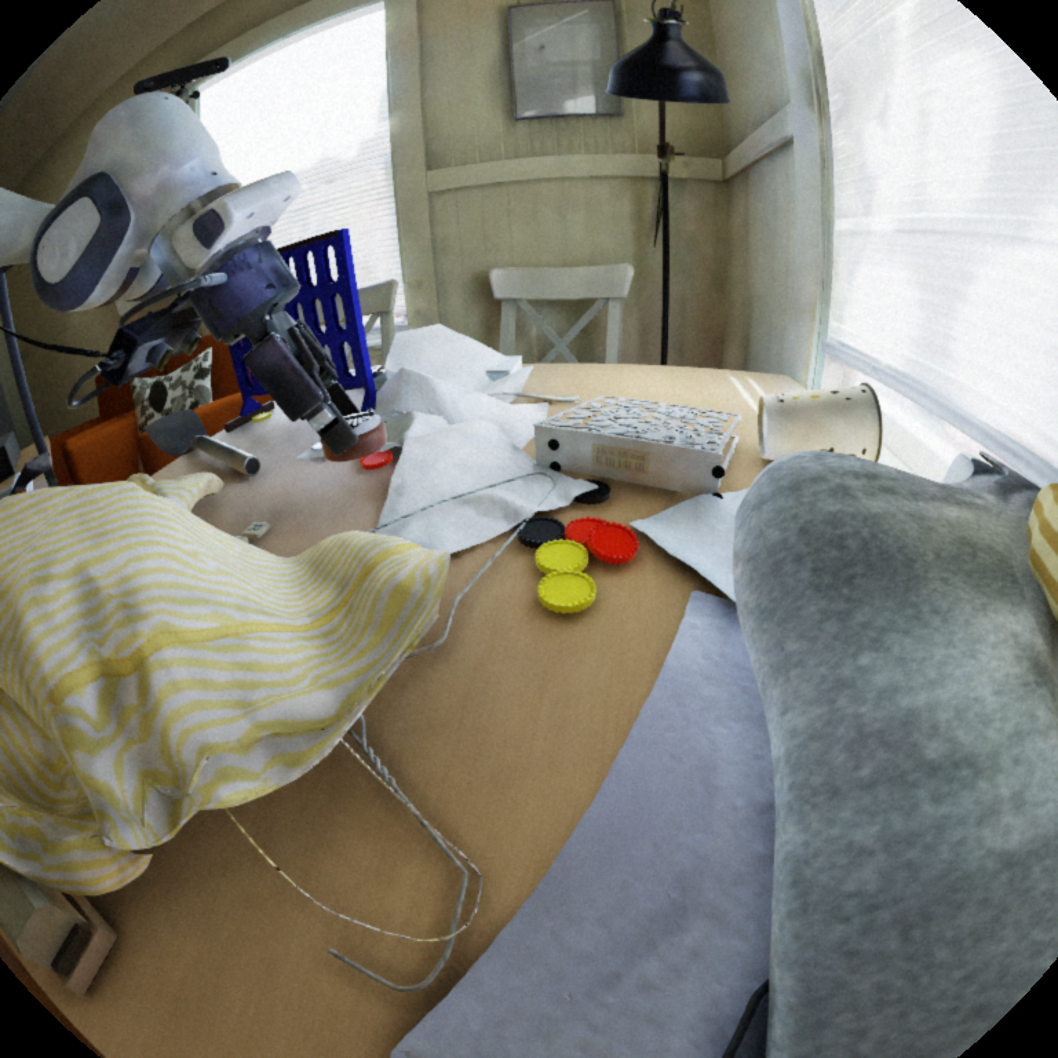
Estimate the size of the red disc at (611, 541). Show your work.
Actual size ≈ 3.2 cm
Opposite edges: (588, 534), (636, 550)
Size in pixels = sqrt((636 - 588)^2 + (550 - 534)^2) = 51 px
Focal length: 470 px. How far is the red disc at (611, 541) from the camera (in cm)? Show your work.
Depth = focal length * actual size / size in pixels = 470 * 3.2 / 51 = 29.5 cm
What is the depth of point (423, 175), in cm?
113.0
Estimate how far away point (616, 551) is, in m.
0.282
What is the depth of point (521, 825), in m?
0.148
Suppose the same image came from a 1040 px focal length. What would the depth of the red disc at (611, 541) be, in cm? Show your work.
Depth = focal length * actual size / size in pixels = 1040 * 3.2 / 51 = 65.3 cm
